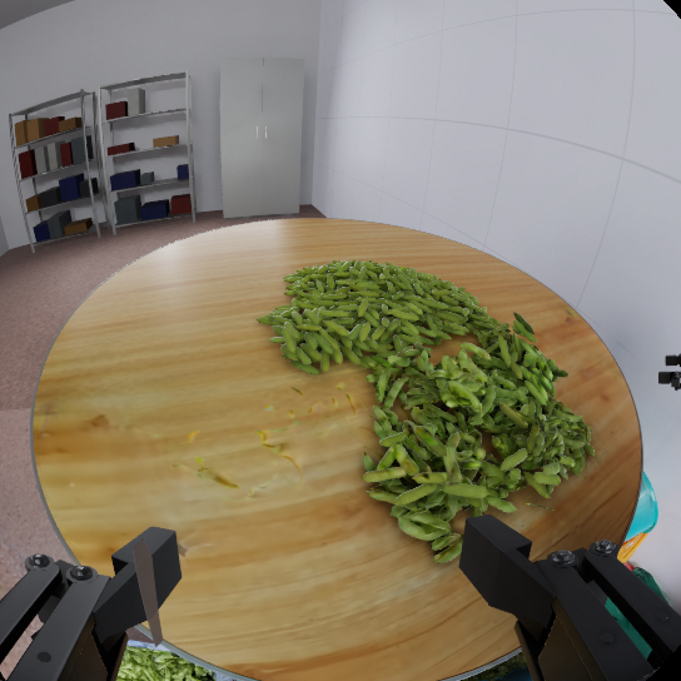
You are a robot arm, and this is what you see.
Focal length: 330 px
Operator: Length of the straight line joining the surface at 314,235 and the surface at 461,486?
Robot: 803 millimetres
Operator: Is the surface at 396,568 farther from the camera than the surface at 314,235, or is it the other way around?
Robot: the surface at 314,235
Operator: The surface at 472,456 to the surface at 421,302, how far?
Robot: 331 millimetres
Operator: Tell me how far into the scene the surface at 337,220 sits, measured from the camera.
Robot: 1066 millimetres
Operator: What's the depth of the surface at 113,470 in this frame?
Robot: 286 millimetres
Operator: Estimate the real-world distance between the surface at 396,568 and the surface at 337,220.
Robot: 1022 millimetres
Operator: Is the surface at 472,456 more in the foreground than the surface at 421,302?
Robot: yes
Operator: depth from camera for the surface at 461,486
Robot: 270 millimetres
